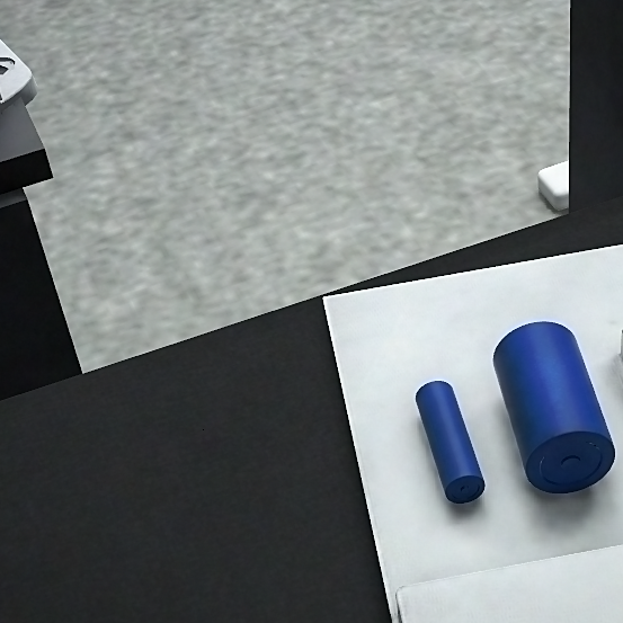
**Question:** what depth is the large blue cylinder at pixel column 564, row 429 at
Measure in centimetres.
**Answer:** Around 53.3 cm.

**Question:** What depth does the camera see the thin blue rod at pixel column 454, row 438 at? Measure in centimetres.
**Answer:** 55.9 cm.

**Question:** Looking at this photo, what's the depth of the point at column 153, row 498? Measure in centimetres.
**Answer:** That's 58.3 cm.

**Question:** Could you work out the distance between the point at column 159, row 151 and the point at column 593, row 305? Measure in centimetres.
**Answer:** Estimated: 147.0 cm.

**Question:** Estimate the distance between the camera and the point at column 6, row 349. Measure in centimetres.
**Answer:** Depth: 78.1 cm.

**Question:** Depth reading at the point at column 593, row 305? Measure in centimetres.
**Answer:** Estimated at 62.4 cm.

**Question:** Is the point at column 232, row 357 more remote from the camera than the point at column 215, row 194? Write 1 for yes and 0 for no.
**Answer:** 0

